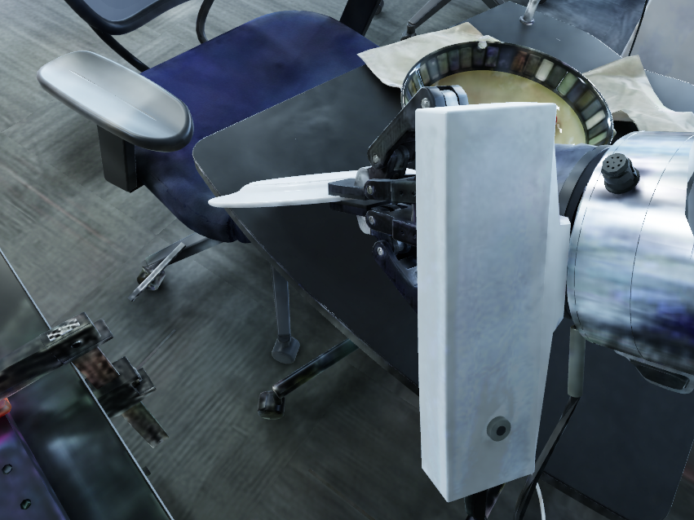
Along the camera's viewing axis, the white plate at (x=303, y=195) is 35.7 centimetres out.
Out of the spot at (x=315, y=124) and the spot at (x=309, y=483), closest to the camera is the spot at (x=315, y=124).
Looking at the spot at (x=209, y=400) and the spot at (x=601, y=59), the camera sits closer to the spot at (x=601, y=59).
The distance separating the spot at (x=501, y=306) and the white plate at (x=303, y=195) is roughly 20.6 centimetres.
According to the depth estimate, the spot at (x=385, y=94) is 61.3 centimetres from the camera.
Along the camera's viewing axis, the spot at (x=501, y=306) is 17.5 centimetres out.
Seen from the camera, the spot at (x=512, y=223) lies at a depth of 16.8 centimetres.
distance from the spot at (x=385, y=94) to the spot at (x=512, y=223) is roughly 47.8 centimetres
